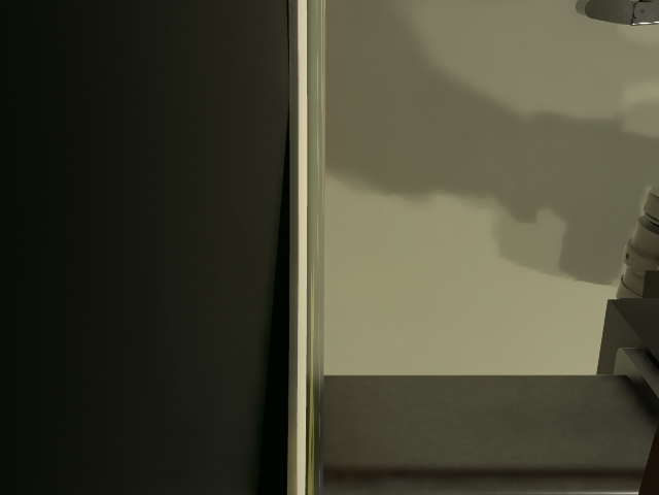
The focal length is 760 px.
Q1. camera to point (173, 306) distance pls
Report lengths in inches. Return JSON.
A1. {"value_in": 2.5}

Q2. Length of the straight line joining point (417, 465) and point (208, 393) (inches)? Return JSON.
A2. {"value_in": 15.6}

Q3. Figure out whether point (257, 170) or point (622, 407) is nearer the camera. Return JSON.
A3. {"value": "point (257, 170)"}

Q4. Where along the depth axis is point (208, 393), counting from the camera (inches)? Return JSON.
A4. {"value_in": 3.3}

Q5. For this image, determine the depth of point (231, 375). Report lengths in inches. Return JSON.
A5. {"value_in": 4.1}

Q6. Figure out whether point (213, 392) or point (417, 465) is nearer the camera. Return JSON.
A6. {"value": "point (213, 392)"}

